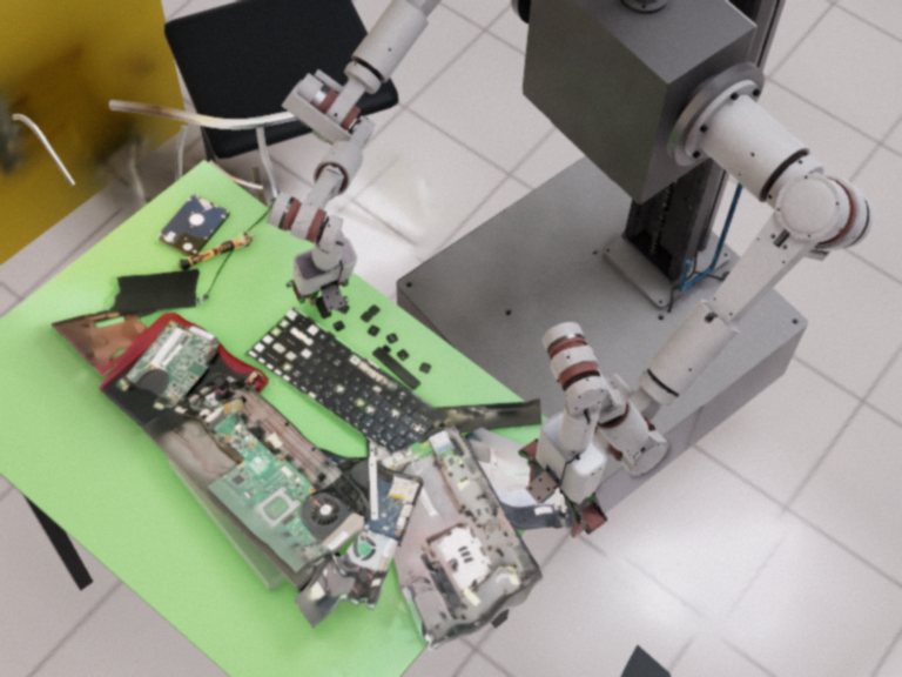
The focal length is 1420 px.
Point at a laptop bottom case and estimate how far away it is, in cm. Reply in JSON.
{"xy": [442, 592], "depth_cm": 198.2}
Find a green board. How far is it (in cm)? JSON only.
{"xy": [183, 366], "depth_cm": 213.6}
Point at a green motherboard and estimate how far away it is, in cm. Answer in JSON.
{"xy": [294, 511], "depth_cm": 197.2}
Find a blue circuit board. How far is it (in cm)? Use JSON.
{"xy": [382, 528], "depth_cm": 197.2}
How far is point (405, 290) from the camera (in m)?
2.694
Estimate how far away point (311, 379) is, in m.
2.149
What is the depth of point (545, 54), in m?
2.064
